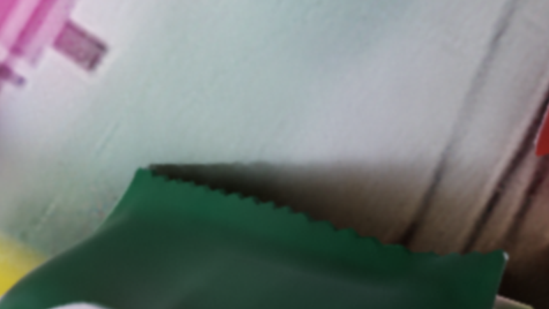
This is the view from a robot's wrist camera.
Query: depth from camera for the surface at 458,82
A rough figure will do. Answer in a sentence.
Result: In this image, the depth of the surface at 458,82 is roughly 0.11 meters.
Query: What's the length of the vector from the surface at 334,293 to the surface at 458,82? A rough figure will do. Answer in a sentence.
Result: The actual distance between the surface at 334,293 and the surface at 458,82 is close to 0.03 meters.
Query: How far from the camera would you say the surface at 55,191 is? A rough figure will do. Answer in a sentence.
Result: The estimated depth of the surface at 55,191 from the camera is 0.12 meters.
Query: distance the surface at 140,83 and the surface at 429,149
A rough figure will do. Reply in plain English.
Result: Straight-line distance, the surface at 140,83 to the surface at 429,149: 0.03 meters.
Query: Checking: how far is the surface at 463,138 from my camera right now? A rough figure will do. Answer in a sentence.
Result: The surface at 463,138 has a depth from the camera of 0.11 meters.
